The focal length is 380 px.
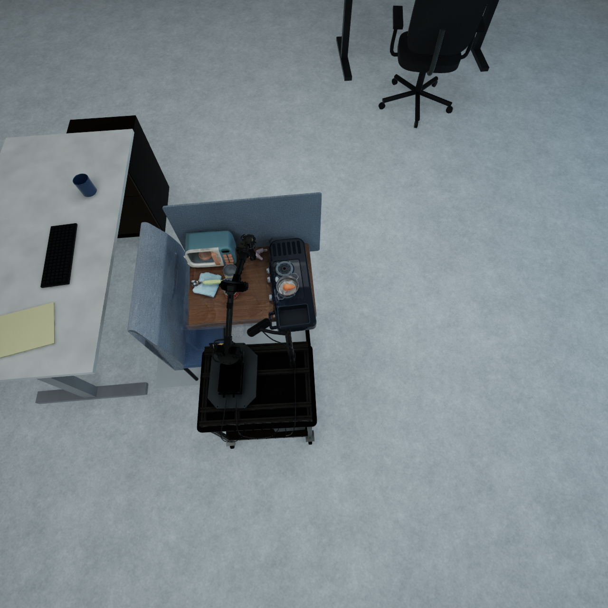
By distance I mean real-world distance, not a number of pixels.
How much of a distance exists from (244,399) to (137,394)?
1.046 metres

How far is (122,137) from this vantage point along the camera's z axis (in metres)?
2.231

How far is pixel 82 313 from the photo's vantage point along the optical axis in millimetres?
1731

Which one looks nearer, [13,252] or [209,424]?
[209,424]

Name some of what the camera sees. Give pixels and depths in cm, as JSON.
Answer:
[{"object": "blue cylindrical container", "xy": [79, 181], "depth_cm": 200.5}, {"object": "black keyboard", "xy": [62, 249], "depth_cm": 187.1}]

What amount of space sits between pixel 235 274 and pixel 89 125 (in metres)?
1.709

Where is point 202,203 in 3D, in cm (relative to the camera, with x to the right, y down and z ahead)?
(-42.8, -42.4, 158.5)

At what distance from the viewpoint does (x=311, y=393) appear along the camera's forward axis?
63.74 inches

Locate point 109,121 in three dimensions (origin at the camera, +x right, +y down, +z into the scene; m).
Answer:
(-1.236, -1.164, 2.402)

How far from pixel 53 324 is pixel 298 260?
3.758ft

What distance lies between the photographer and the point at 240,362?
1594 mm

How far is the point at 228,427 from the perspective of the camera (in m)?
1.562

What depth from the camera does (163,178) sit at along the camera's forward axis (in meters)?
2.865

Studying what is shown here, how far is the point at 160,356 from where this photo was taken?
1756mm

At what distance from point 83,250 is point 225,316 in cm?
83.9

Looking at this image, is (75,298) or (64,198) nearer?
(75,298)

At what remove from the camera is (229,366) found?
1561 mm

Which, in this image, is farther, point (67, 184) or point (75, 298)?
point (67, 184)
